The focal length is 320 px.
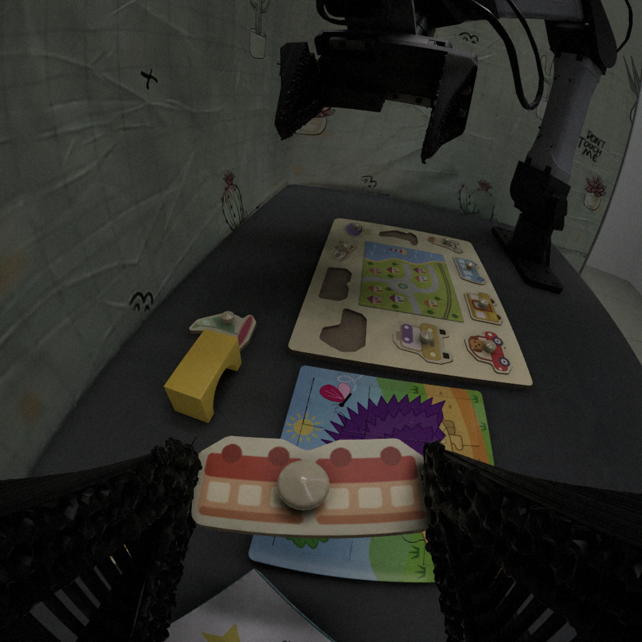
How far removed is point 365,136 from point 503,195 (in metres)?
0.303

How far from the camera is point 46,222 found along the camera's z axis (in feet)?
0.462

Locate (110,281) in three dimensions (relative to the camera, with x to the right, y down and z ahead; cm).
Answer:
(-17.0, -3.2, 21.5)

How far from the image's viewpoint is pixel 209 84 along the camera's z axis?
26.6cm

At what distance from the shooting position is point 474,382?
0.235 meters

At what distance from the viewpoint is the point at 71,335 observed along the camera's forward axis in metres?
0.180

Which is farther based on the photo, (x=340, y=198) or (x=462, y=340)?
(x=340, y=198)

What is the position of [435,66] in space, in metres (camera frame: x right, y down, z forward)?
(0.078, -0.172, 0.156)

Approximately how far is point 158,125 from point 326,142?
41.2 centimetres

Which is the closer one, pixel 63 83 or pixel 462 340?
pixel 63 83

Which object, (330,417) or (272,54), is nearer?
(330,417)

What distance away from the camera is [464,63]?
0.137 meters

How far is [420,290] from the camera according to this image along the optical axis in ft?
1.061

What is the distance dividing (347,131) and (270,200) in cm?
20.3

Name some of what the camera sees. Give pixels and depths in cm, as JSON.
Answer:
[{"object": "hedgehog puzzle board", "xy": [307, 372], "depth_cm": 23.1}, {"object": "yellow arch block", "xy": [199, 363], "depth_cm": 19.9}]

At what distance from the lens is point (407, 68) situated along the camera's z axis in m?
0.165

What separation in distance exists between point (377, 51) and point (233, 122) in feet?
0.823

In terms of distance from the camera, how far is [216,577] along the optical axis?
12.1 cm
